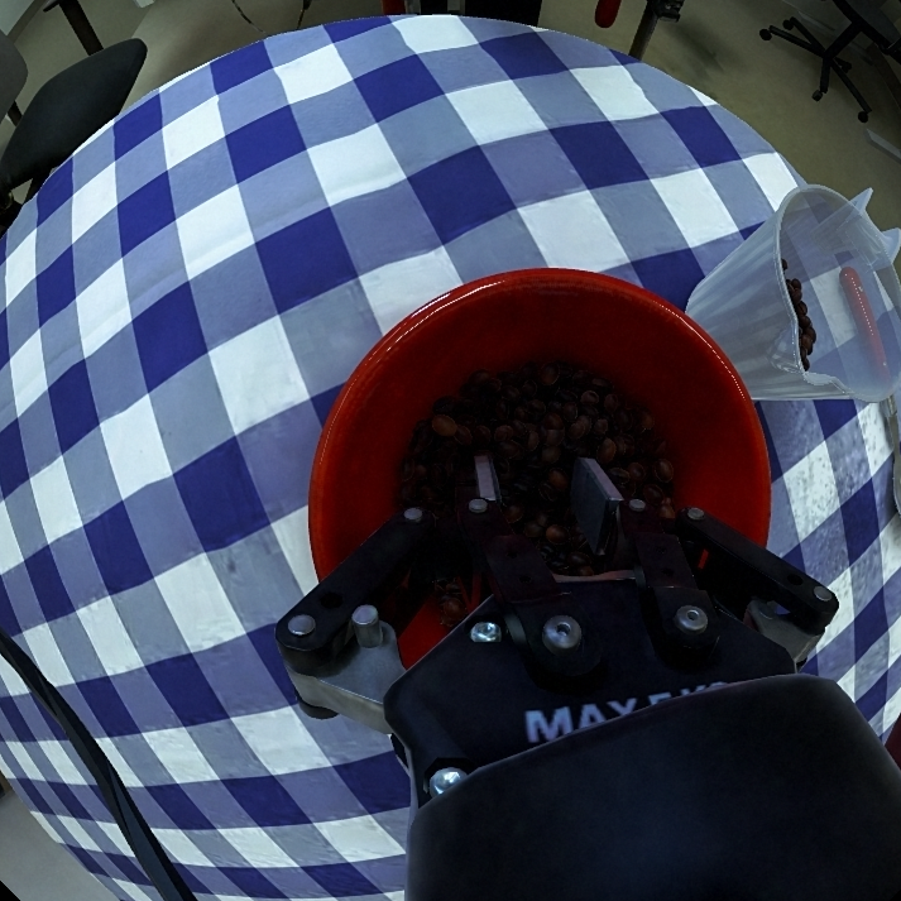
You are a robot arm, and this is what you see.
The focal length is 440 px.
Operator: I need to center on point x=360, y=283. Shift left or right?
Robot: left
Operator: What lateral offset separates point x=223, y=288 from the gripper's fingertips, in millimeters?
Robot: 144 to the left
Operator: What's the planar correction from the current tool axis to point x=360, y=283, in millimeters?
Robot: 73 to the left / 73 up
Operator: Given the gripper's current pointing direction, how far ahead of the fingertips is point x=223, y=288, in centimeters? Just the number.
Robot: 4.7
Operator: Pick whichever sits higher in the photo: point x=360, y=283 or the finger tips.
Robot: point x=360, y=283
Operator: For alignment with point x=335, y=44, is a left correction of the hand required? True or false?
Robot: true
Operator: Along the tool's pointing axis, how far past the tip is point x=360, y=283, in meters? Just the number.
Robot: 0.046
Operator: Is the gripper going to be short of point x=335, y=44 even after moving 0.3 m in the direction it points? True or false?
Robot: false
